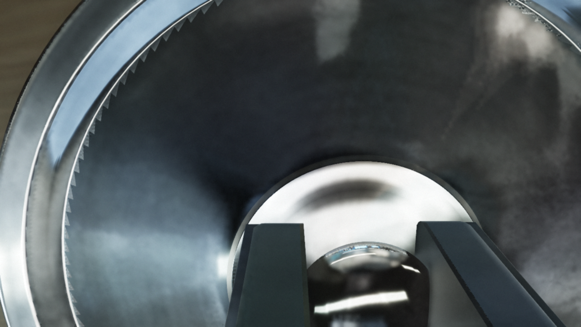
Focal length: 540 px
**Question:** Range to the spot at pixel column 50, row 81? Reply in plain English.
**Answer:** The camera depth at the spot at pixel column 50, row 81 is 0.066 m.

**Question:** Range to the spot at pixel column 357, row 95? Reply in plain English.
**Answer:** The camera depth at the spot at pixel column 357, row 95 is 0.067 m.

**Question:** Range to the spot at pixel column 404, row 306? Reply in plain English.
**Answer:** The camera depth at the spot at pixel column 404, row 306 is 0.062 m.

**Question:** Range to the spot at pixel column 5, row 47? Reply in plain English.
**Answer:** The camera depth at the spot at pixel column 5, row 47 is 0.129 m.

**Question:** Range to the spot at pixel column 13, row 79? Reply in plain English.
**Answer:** The camera depth at the spot at pixel column 13, row 79 is 0.131 m.

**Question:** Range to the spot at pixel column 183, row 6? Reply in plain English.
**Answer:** The camera depth at the spot at pixel column 183, row 6 is 0.066 m.

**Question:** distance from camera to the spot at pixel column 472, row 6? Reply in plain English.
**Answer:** The camera is separated from the spot at pixel column 472, row 6 by 0.066 m.

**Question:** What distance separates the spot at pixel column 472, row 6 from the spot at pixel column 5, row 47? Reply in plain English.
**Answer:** Taking depth into account, the spot at pixel column 472, row 6 and the spot at pixel column 5, row 47 are 0.111 m apart.

